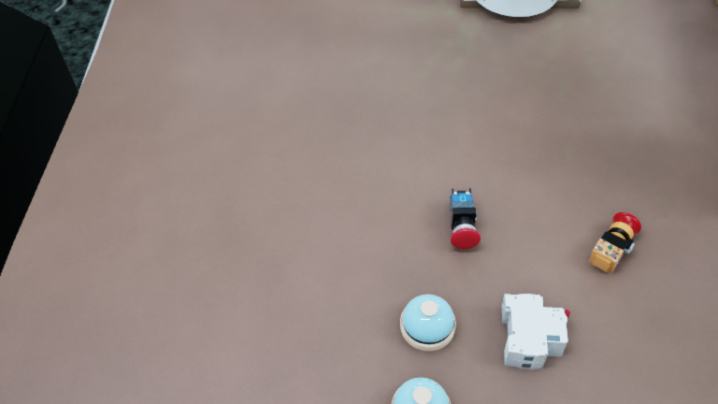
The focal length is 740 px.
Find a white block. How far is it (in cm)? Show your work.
Pixel: (543, 339)
Edges: (535, 294), (535, 369)
Apparent span = 369 - 294 = 75 px
True span ≈ 8.5 cm
Distance from the camera = focal length * true span / apparent span = 740 * 8.5 / 75 = 83.9 cm
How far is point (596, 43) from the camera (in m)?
1.187
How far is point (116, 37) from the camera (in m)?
1.226
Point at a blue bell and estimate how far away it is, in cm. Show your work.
Pixel: (423, 320)
Edges: (428, 294), (428, 350)
Apparent span = 350 - 294 = 56 px
True span ≈ 6.4 cm
Distance from the camera = focal length * true span / apparent span = 740 * 6.4 / 56 = 84.6 cm
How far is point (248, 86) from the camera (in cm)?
114.7
